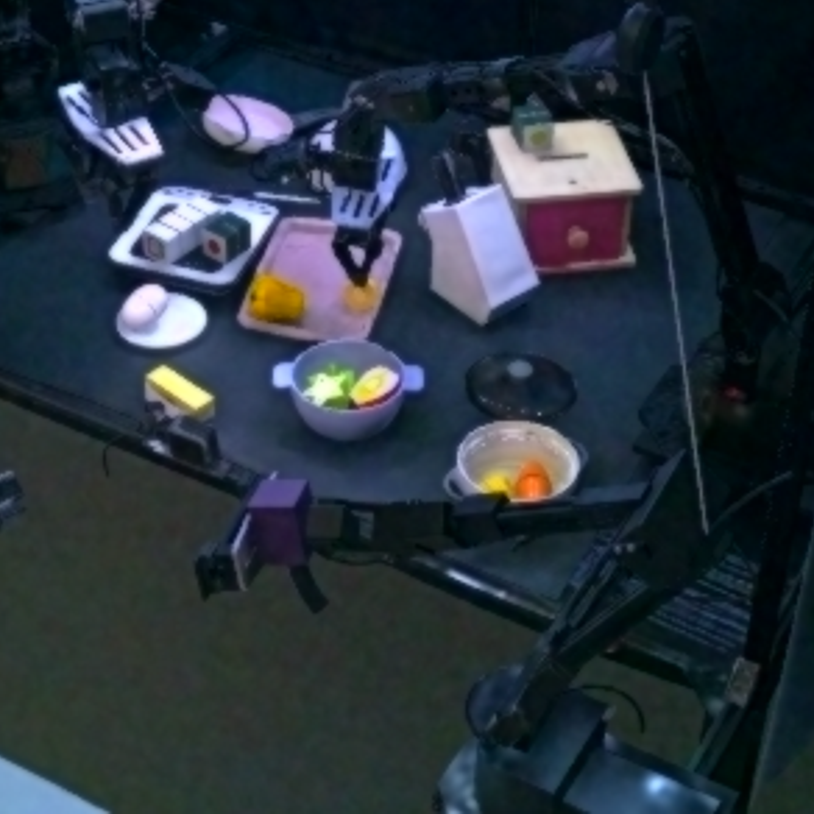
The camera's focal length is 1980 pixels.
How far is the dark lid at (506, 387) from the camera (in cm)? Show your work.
True span ≈ 12.0 cm
Edge pixels: (463, 387), (576, 387)
Span in pixels = 576 - 463 = 113 px
Depth = focal length · true span / span in pixels = 1980 · 12.0 / 113 = 210.3 cm
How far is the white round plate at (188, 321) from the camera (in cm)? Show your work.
True span ≈ 9.7 cm
Edge pixels: (124, 337), (203, 309)
Span in pixels = √((203 - 124)² + (337 - 309)²) = 84 px
Depth = focal length · true span / span in pixels = 1980 · 9.7 / 84 = 228.6 cm
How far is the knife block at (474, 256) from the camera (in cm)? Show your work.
True span ≈ 14.0 cm
Edge pixels: (454, 203), (498, 317)
Span in pixels = √((498 - 454)² + (317 - 203)²) = 122 px
Depth = focal length · true span / span in pixels = 1980 · 14.0 / 122 = 227.2 cm
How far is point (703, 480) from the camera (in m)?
1.46
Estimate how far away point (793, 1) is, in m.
2.26
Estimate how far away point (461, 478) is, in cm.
192.3
